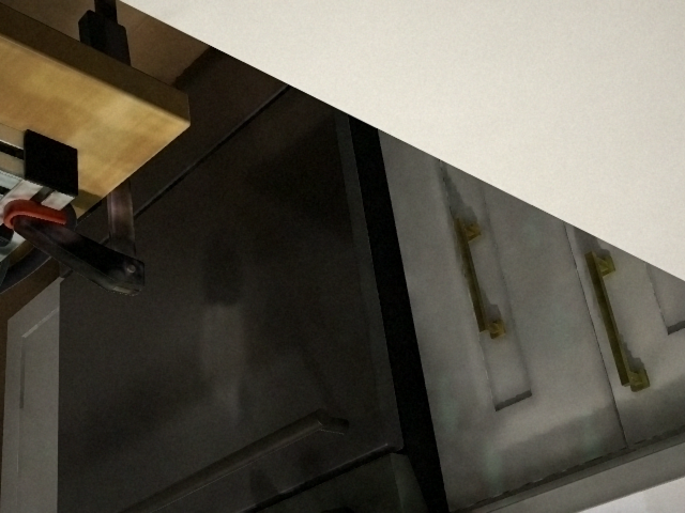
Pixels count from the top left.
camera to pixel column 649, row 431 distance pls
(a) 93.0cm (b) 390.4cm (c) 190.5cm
a
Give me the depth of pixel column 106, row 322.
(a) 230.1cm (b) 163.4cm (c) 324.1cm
b
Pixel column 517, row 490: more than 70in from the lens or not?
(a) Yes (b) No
b
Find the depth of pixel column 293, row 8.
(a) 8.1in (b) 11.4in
b
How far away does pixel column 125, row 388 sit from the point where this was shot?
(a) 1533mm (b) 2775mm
a
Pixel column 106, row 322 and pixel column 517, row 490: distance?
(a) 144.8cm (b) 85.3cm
b
